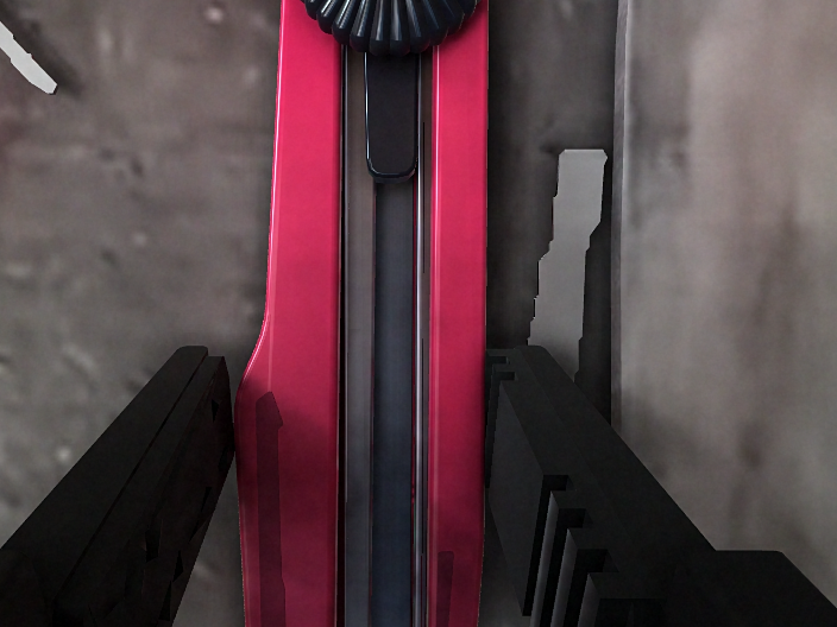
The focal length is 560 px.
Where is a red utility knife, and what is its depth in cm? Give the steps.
Location: (318, 548)
Endpoints: (261, 328), (486, 329)
Span in the image = sqrt((486 - 261)**2 + (329 - 328)**2) = 225 px
Actual span ~ 2.7 cm
Depth = focal length * actual span / span in the image = 560 * 2.7 / 225 = 6.7 cm
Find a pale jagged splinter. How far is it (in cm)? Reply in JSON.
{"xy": [46, 82], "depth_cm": 7.5}
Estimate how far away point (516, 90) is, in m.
0.079
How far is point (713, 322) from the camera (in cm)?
7.4
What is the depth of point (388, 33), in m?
0.064
